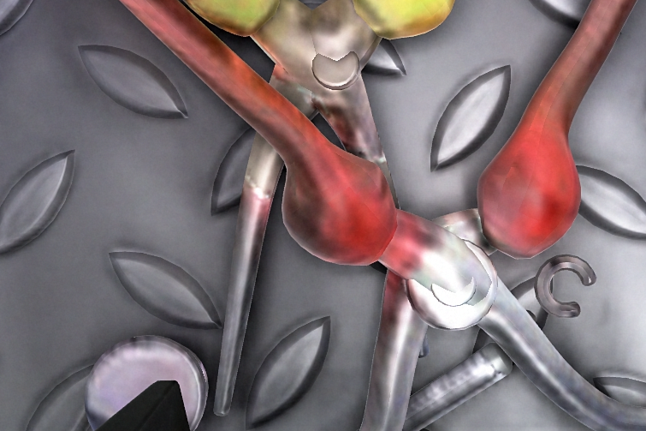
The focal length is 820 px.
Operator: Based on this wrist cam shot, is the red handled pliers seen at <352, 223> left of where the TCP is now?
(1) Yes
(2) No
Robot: (1) Yes
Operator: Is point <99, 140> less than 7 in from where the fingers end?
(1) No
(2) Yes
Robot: (2) Yes
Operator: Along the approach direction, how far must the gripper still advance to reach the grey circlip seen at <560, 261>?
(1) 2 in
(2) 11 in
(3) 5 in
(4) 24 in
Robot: (1) 2 in
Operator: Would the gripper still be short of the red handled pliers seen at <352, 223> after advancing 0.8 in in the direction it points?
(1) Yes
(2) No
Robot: (1) Yes
